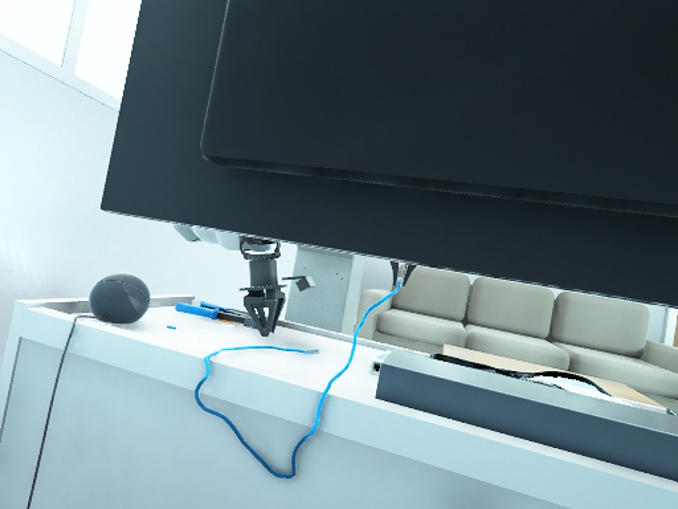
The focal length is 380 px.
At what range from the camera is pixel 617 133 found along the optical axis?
0.966ft

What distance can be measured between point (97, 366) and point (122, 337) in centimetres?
6.8

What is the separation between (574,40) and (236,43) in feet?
1.018

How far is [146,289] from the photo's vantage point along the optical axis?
2.326 feet

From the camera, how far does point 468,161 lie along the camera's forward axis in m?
0.323

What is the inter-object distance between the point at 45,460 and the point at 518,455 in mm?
675

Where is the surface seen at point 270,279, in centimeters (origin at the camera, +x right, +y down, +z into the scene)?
(-13.8, 5.0, 77.9)

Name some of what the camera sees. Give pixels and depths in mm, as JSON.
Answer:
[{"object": "black soundbar", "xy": [633, 450], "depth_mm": 410}, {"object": "dark grey ball speaker", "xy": [111, 293], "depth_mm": 661}]

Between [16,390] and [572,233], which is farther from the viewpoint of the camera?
[16,390]

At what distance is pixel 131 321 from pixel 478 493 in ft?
1.999

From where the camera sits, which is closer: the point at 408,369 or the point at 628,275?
the point at 628,275

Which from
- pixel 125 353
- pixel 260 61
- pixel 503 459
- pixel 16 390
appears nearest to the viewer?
pixel 260 61

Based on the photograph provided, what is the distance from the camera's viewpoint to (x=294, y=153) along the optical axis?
1.206 feet

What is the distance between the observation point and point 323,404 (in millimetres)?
472

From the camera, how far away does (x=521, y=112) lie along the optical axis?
12.39 inches

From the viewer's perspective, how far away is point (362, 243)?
38.0cm

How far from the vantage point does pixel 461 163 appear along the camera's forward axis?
32.5cm

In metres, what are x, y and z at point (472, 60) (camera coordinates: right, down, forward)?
(0.114, -0.166, 0.329)
